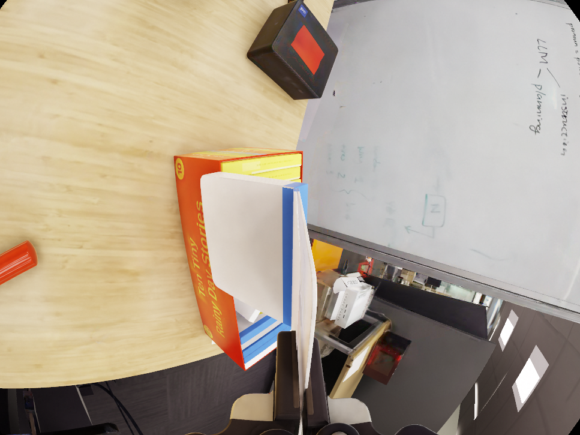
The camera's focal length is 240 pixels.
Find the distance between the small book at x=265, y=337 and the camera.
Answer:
Around 288 mm.
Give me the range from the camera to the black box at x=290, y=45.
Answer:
Around 257 mm.
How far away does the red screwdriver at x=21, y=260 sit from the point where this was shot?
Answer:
Around 116 mm.
